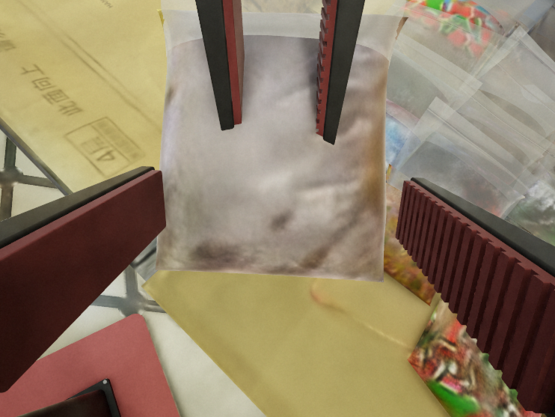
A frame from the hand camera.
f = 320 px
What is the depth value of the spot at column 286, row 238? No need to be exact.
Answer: about 13 cm
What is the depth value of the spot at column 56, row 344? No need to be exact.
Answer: about 103 cm
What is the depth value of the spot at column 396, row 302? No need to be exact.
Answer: about 35 cm
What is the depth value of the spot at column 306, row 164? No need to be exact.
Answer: about 13 cm
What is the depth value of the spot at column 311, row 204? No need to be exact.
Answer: about 13 cm
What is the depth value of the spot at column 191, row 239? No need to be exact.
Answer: about 14 cm
